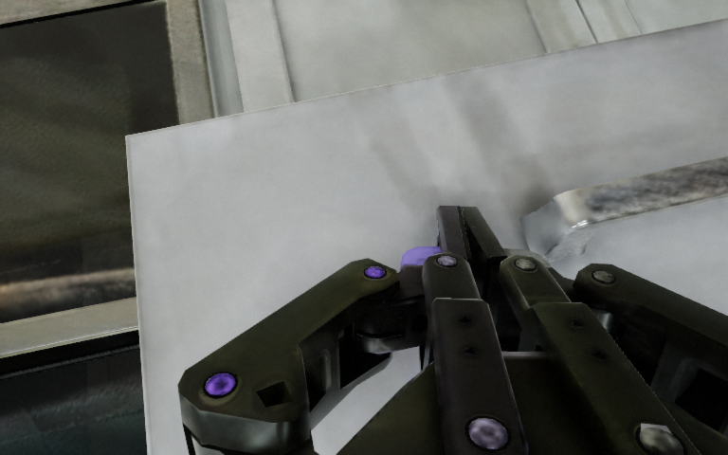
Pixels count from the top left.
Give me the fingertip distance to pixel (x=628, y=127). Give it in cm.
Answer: 8.7 cm
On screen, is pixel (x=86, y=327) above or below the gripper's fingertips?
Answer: below
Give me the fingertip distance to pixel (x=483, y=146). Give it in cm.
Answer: 4.2 cm
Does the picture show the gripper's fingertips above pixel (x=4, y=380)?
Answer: yes
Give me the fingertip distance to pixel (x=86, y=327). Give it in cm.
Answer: 40.3 cm
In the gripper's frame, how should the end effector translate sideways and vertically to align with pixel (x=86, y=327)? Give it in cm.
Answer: left: 28.3 cm, down: 20.4 cm
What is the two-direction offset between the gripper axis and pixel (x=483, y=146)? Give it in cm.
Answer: right: 1.5 cm, up: 1.9 cm
